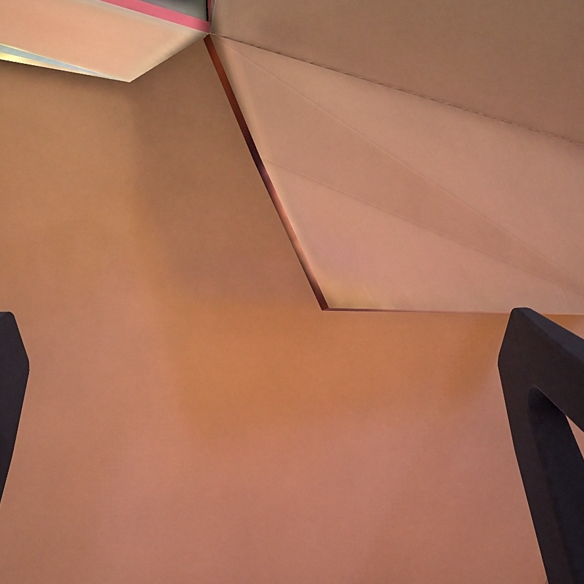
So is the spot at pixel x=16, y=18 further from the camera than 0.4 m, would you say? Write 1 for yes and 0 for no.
0
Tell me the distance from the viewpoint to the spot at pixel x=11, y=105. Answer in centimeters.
24 cm.
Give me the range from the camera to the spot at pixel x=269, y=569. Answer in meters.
About 0.32 m from the camera.
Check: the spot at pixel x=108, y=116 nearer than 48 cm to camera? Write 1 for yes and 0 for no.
1
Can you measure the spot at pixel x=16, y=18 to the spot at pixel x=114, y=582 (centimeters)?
Best guess: 23 cm.
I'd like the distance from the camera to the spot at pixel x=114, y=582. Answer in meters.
About 0.28 m.
